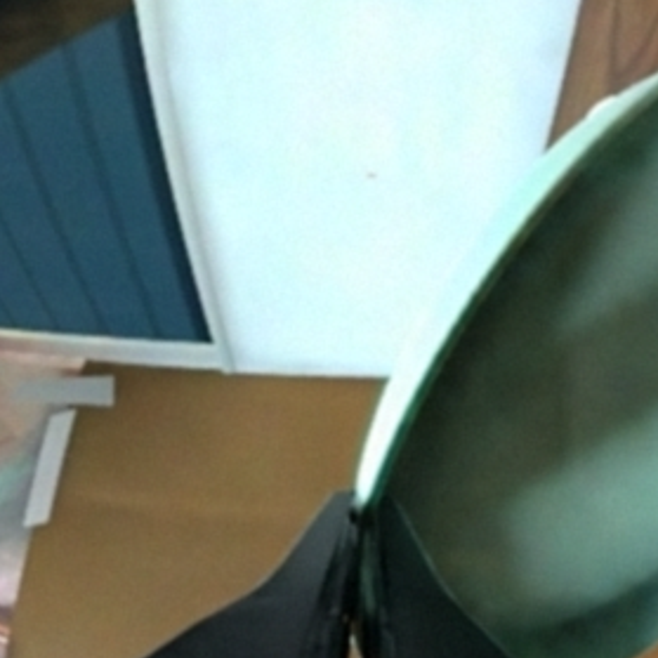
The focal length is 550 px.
Operator: What is the distance between the camera and pixel <321, 456> in inches? A rough figure will do.
Robot: 29 inches.
Operator: What's the z-distance of the pale green plate at <571, 319> from the camera in inches? A rough figure will do.
Robot: 4 inches.
Operator: I'd like to know the distance between pixel <390, 251> and the pale green plate at <571, 319>. (in inches) A rough figure will do.
Robot: 20 inches.
Operator: How far does the camera sit from pixel <213, 76> in inches? A rough figure will do.
Robot: 18 inches.
Operator: Camera distance of pixel <201, 571> in inches? A rough figure will do.
Robot: 25 inches.
